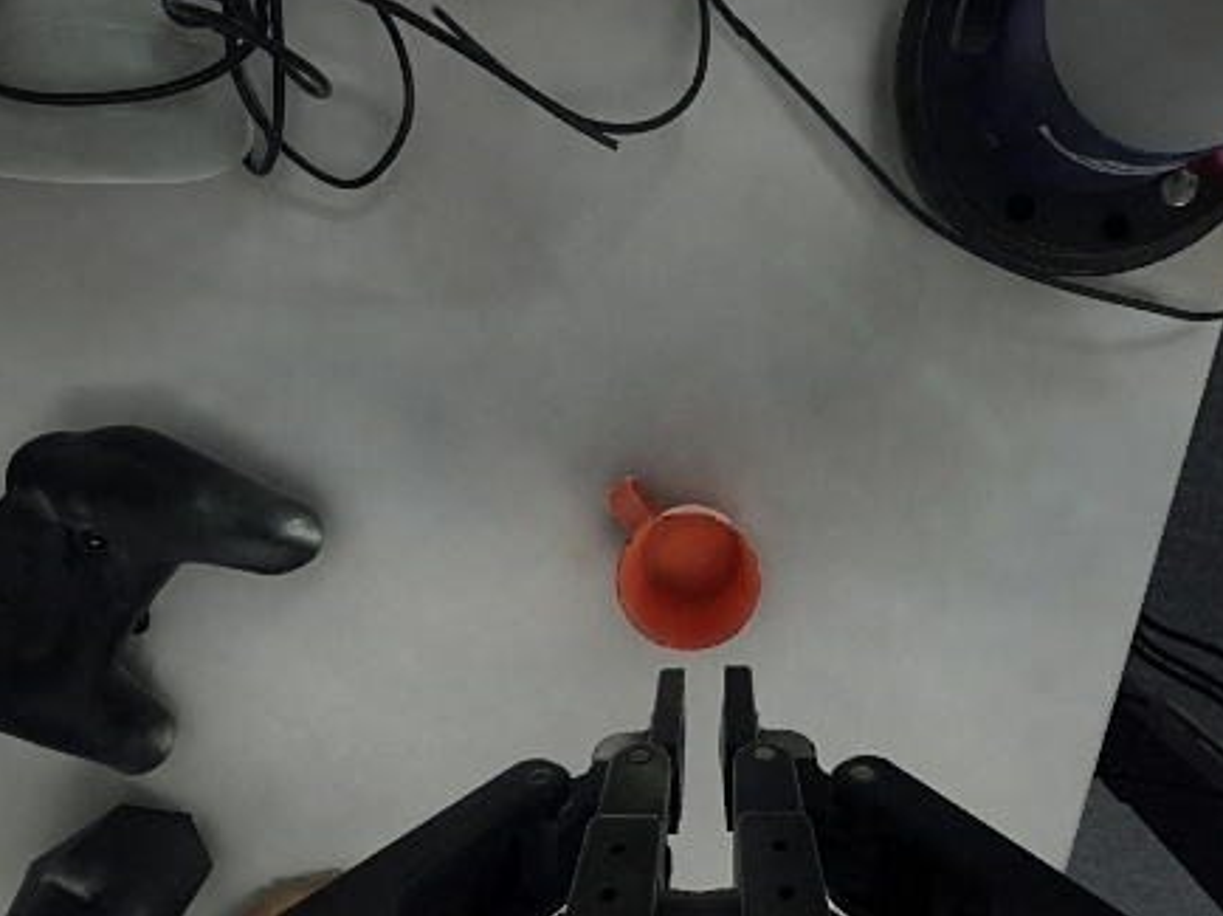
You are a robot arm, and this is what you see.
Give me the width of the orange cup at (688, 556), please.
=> Approximately 5.8 cm
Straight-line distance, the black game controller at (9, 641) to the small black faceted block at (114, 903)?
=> Approximately 11.9 cm
